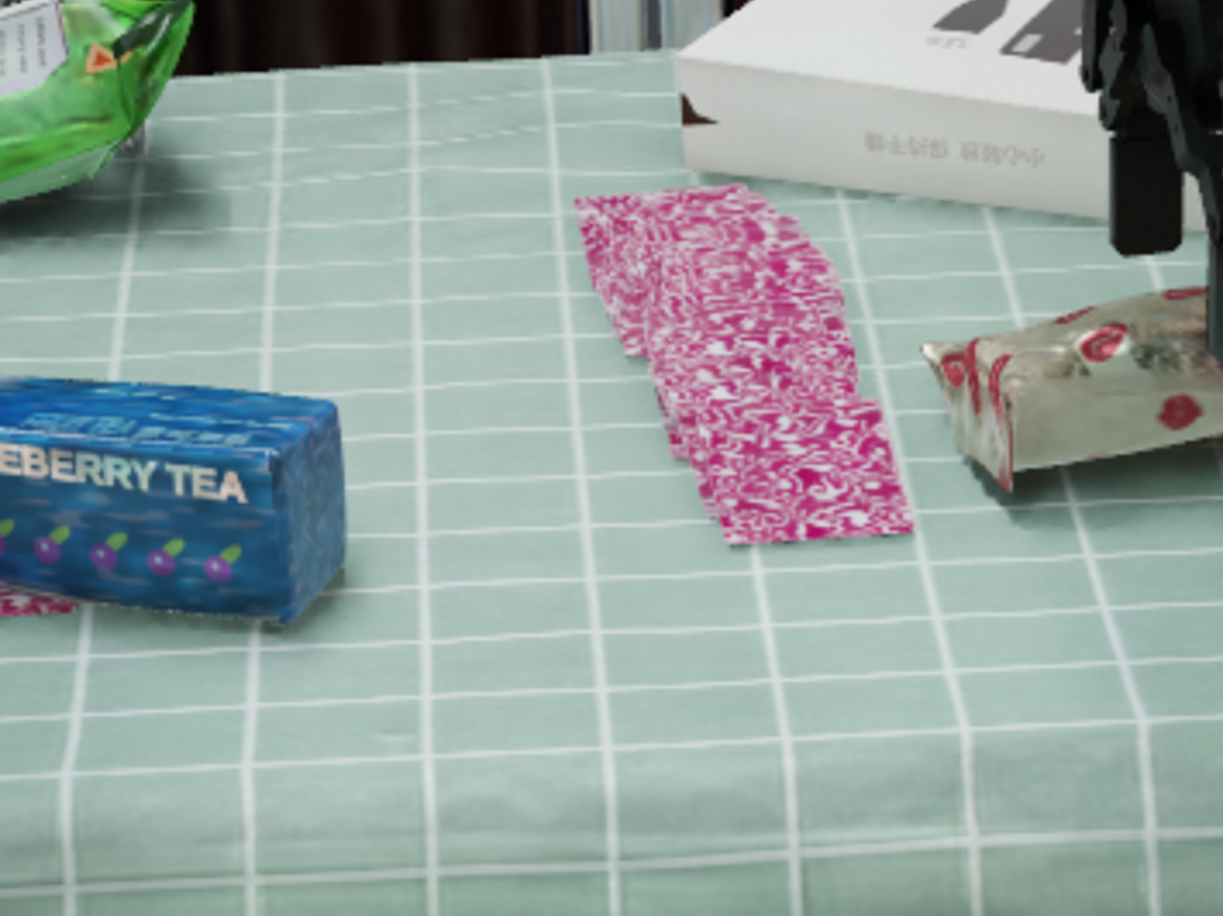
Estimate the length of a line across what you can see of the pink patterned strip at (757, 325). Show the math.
Physical span ≈ 6.5 cm
Endpoints: (644, 325), (850, 325)
Span in pixels = 850 - 644 = 206 px
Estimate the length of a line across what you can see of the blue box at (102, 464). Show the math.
Physical span ≈ 6.5 cm
Endpoints: (91, 602), (109, 382)
Span in pixels = sqrt((109 - 91)^2 + (602 - 382)^2) = 221 px
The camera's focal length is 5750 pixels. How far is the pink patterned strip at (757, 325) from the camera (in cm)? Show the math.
Distance = focal length * physical span / span in pixels = 5750 * 6.5 / 206 = 181.4 cm
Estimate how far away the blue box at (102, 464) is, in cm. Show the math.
Distance = focal length * physical span / span in pixels = 5750 * 6.5 / 221 = 169.1 cm
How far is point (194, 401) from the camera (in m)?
1.637
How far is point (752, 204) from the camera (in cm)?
191.3
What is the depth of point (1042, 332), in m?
1.701
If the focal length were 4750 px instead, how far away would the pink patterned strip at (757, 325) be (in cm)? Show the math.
Distance = focal length * physical span / span in pixels = 4750 * 6.5 / 206 = 149.9 cm
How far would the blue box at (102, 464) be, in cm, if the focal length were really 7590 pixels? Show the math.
Distance = focal length * physical span / span in pixels = 7590 * 6.5 / 221 = 223.2 cm
